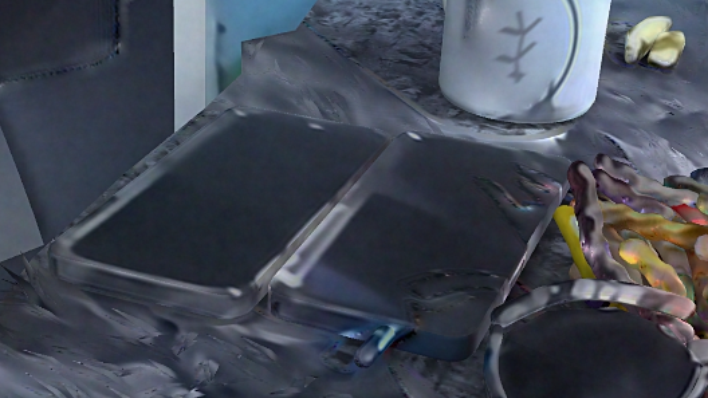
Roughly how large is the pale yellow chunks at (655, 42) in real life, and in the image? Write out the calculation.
Physical size ≈ 3.2 cm
Endpoints: (624, 42), (685, 42)
Apparent size = 685 - 624 = 61 px
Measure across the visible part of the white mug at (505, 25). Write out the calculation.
Physical size ≈ 7.6 cm
Endpoints: (443, 24), (605, 29)
Apparent size = √((605 - 443)² + (29 - 24)²) = 162 px
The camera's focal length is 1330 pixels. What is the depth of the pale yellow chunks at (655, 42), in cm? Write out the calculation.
Depth = focal length · physical size / apparent size = 1330 · 3.2 / 61 = 69.8 cm
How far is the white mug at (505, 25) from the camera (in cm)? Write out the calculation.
Depth = focal length · physical size / apparent size = 1330 · 7.6 / 162 = 62.4 cm
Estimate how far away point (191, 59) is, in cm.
100.1
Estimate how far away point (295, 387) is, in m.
0.43
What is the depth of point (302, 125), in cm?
58.7
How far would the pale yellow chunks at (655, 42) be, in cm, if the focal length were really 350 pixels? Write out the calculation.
Depth = focal length · physical size / apparent size = 350 · 3.2 / 61 = 18.4 cm
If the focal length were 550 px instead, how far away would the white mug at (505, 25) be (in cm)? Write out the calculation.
Depth = focal length · physical size / apparent size = 550 · 7.6 / 162 = 25.8 cm
